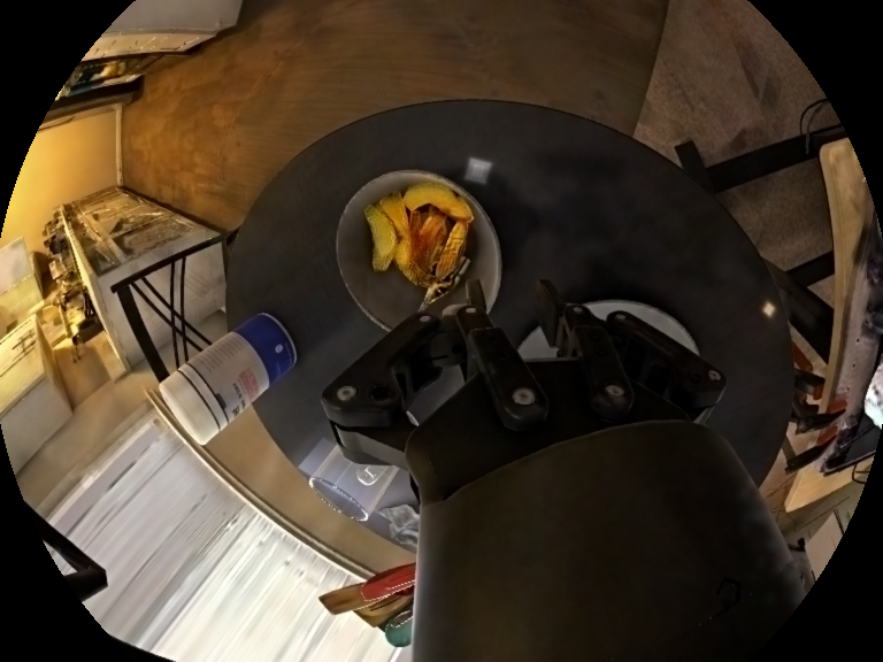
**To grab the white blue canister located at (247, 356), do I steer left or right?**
left

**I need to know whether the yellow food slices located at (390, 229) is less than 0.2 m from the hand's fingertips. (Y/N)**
Y

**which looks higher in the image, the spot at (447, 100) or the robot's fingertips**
the spot at (447, 100)

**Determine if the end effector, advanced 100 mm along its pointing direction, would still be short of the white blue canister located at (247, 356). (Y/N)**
Y

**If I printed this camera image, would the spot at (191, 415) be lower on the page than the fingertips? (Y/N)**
Y

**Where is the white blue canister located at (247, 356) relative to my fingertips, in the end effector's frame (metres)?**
left: 0.312 m, down: 0.152 m, forward: 0.141 m

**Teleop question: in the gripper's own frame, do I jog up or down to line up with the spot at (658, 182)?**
up

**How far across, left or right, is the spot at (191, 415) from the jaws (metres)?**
left: 0.346 m

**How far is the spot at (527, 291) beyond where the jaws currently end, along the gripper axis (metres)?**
0.101 m

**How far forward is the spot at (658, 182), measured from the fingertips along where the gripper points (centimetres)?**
6.6 cm

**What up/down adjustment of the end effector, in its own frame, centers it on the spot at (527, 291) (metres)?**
down: 0.039 m

